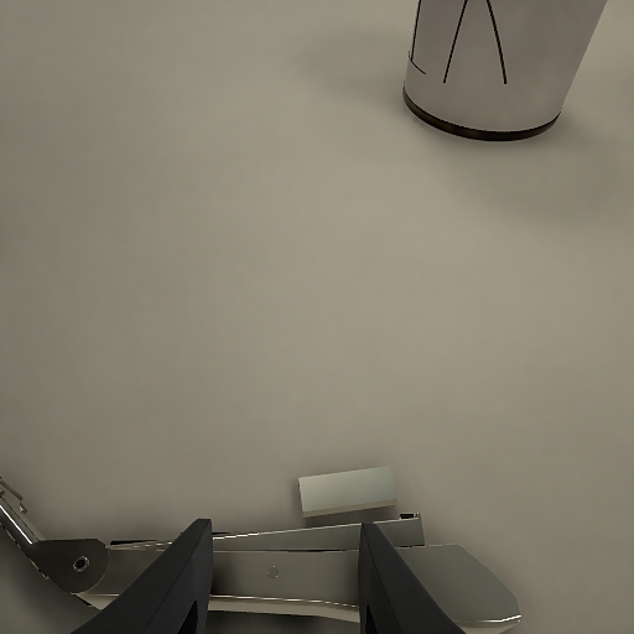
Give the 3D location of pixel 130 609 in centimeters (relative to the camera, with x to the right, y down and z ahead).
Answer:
(-2.5, 4.0, 6.9)

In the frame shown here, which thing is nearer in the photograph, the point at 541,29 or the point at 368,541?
the point at 368,541

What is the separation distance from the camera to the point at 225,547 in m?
0.12

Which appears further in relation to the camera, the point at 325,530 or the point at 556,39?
the point at 556,39

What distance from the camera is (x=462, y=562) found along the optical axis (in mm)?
111

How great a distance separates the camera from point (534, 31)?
0.21 metres

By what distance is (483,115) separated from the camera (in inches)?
9.45

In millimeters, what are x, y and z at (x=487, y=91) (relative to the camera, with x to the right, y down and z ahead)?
(78, -103, 231)

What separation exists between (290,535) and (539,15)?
21.8 centimetres

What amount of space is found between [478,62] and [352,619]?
22.1 centimetres

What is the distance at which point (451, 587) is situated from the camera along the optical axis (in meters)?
0.11

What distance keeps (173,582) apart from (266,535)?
0.141ft

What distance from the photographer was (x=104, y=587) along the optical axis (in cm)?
10.8

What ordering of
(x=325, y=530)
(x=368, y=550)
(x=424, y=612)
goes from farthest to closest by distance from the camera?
(x=325, y=530) → (x=368, y=550) → (x=424, y=612)

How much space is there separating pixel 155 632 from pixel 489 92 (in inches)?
9.48

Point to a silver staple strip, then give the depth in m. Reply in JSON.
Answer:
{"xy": [347, 494], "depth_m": 0.132}

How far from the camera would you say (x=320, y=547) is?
115 mm

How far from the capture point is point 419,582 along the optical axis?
3.10 inches
